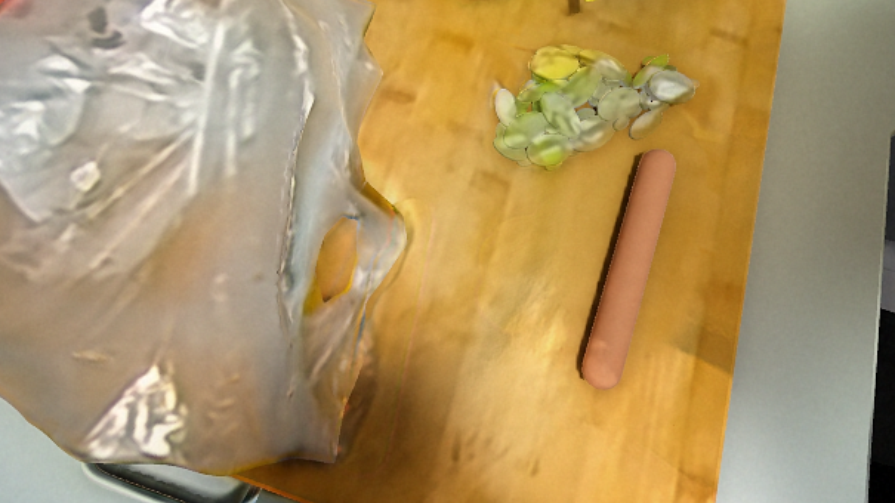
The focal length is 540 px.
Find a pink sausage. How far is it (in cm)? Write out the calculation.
Position in the image: (648, 203)
Edge pixels: (597, 388), (659, 149)
Apparent size = √((659 - 597)² + (388 - 149)²) = 247 px
True size ≈ 12.6 cm
Depth = focal length × true size / apparent size = 540 × 12.6 / 247 = 27.5 cm
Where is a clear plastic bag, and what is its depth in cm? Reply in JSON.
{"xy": [169, 243], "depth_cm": 21.6}
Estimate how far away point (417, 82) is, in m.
0.317
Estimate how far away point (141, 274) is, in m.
0.218
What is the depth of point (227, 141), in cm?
20.8
